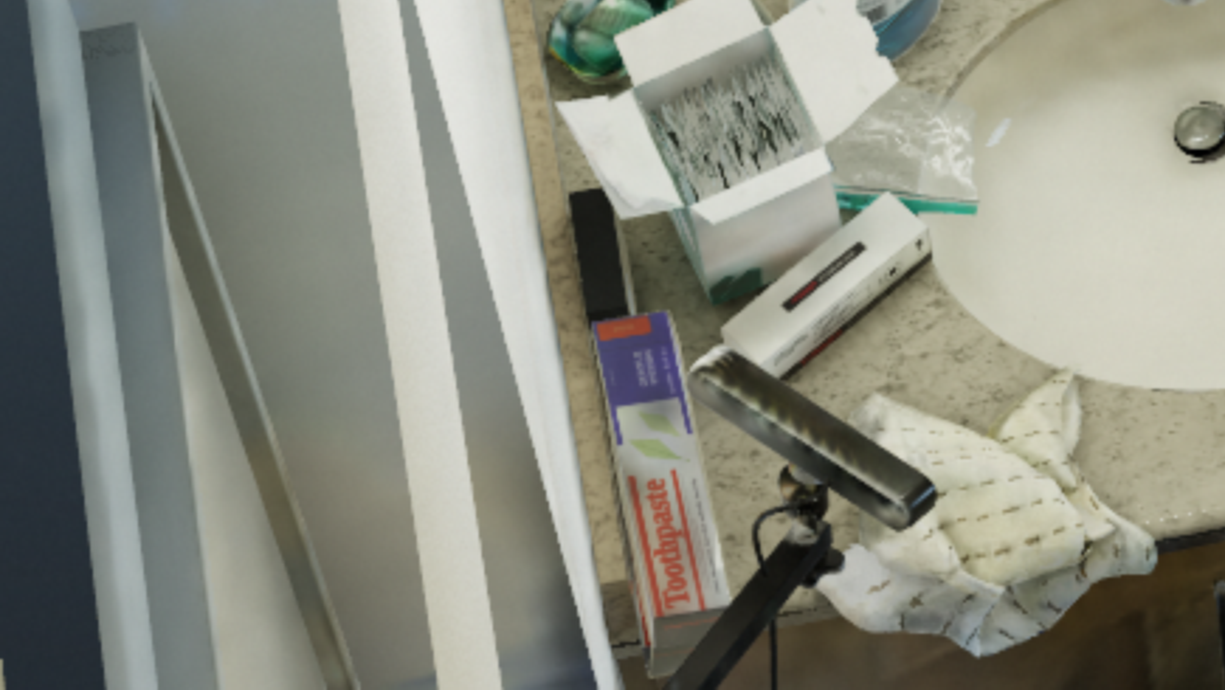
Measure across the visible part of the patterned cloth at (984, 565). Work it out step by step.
Physical span ~ 14.9 cm
Edge pixels: (965, 428), (997, 650)
Apparent span = sqrt((997 - 965)**2 + (650 - 428)**2) = 224 px
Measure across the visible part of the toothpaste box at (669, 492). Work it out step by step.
Physical span ~ 6.0 cm
Edge pixels: (619, 500), (709, 486)
Apparent span = sqrt((709 - 619)**2 + (500 - 486)**2) = 91 px
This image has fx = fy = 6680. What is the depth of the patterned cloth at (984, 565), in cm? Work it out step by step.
Depth = focal length * physical span / apparent span = 6680 * 14.9 / 224 = 444.3 cm
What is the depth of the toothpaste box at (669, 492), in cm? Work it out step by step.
Depth = focal length * physical span / apparent span = 6680 * 6.0 / 91 = 440.4 cm
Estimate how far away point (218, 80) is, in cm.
348.3
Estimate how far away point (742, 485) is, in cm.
447.6
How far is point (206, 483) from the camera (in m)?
3.507
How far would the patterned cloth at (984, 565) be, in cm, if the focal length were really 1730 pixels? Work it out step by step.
Depth = focal length * physical span / apparent span = 1730 * 14.9 / 224 = 115.1 cm
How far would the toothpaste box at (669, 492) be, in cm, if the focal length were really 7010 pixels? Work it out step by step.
Depth = focal length * physical span / apparent span = 7010 * 6.0 / 91 = 462.2 cm
